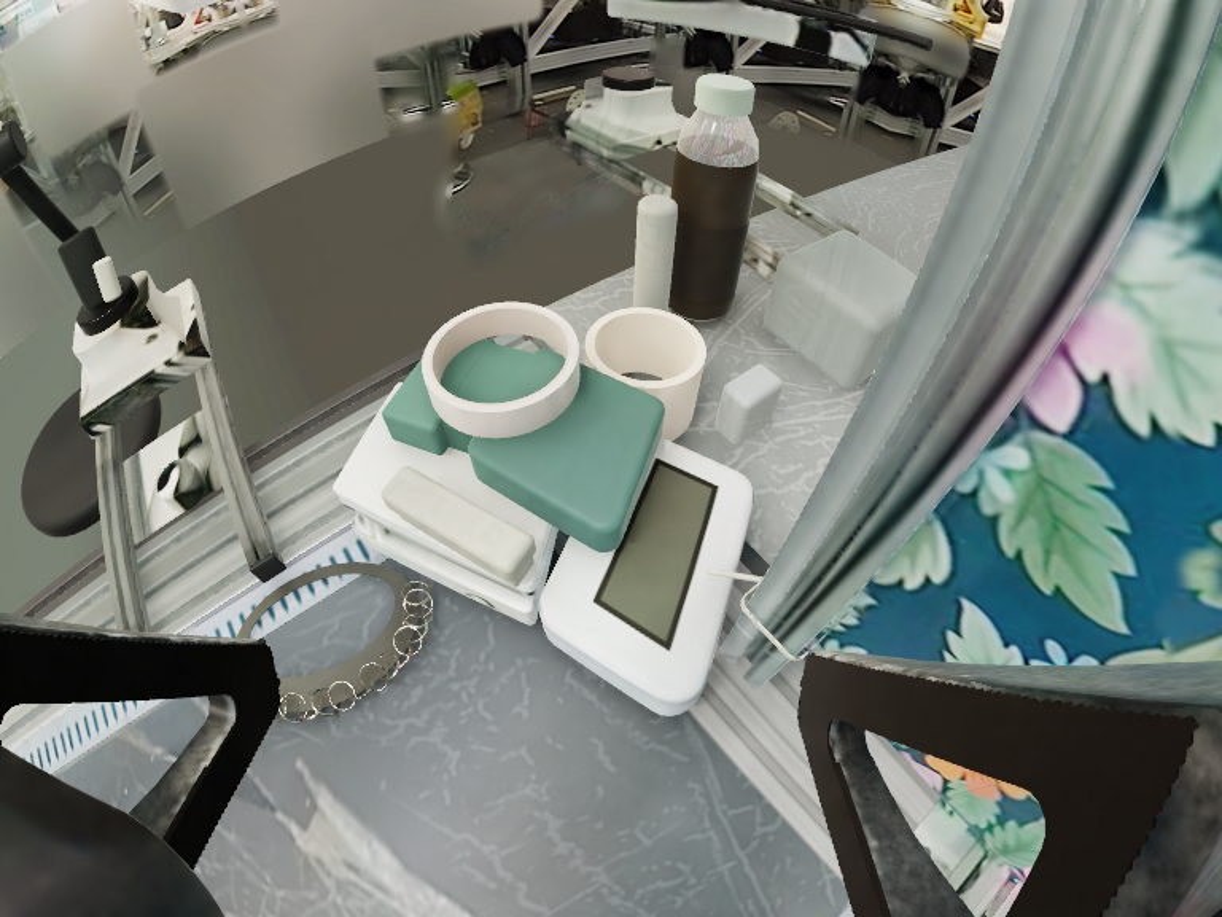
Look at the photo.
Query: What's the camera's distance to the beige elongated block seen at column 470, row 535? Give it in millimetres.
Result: 274
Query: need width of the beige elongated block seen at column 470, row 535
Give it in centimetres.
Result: 2.6
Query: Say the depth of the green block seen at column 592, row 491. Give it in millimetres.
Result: 290
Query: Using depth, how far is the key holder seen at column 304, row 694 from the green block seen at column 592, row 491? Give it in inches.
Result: 8.3
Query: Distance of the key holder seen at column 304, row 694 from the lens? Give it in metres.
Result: 0.287
